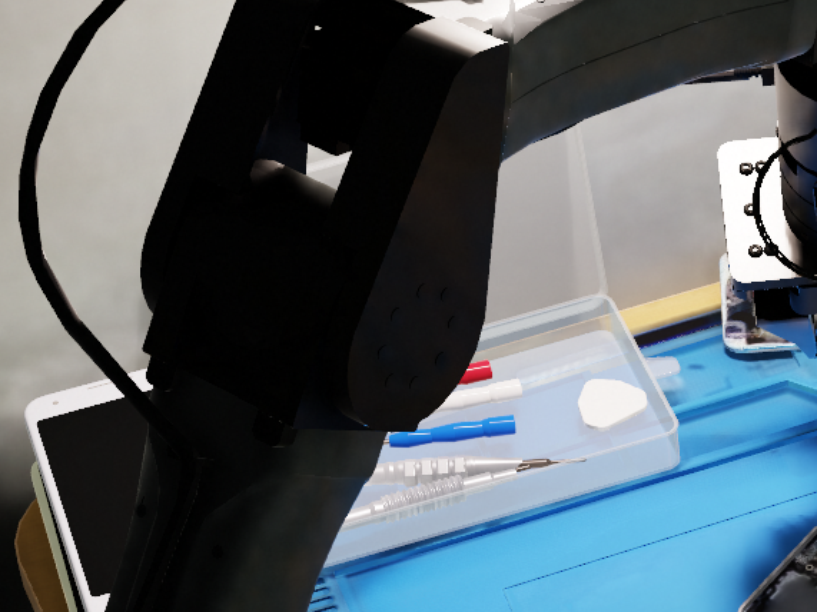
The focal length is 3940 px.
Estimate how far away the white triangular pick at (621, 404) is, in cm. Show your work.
Actual size ~ 3.0 cm
Opposite edges: (578, 404), (646, 404)
Size in the image = 646 - 578 = 68 px
Depth = focal length * actual size / size in the image = 3940 * 3.0 / 68 = 173.8 cm
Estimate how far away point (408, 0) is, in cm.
122.7
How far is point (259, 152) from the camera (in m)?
1.25
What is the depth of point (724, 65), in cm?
132.8
